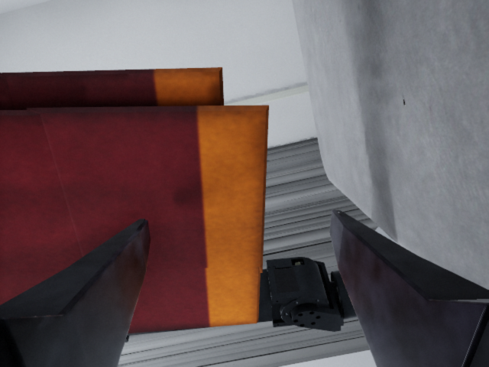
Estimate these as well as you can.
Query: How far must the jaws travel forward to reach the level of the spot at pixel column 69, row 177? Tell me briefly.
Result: 0.01 m from the fingertips.
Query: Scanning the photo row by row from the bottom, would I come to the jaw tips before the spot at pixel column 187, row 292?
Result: No.
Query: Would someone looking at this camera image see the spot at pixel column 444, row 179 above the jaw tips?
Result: Yes.
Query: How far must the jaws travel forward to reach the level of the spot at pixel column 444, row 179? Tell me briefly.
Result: 0.11 m from the fingertips.
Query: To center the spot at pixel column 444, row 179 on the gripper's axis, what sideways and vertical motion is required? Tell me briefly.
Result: Move 0.15 m right and 0.04 m down.
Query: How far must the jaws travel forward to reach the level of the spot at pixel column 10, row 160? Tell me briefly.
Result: 0.01 m from the fingertips.
